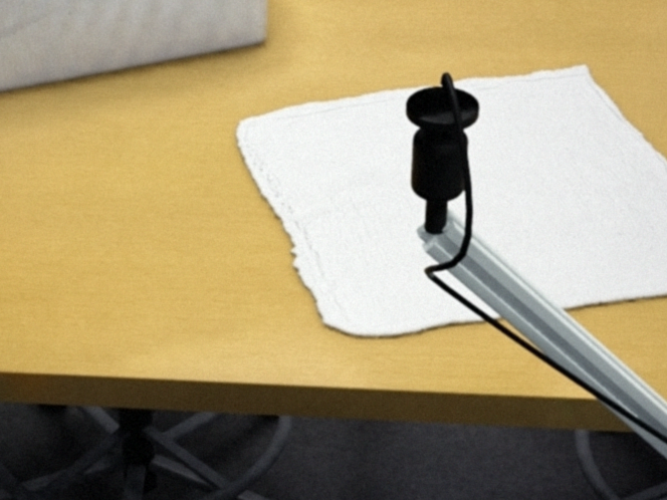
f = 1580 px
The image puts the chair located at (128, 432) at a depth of 248 cm.
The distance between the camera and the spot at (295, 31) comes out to 189 cm.
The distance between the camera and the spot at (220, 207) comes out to 159 cm.
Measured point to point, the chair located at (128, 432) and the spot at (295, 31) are 85 cm apart.
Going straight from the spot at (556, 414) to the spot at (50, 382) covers 44 cm.
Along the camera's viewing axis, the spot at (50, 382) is 137 cm out.
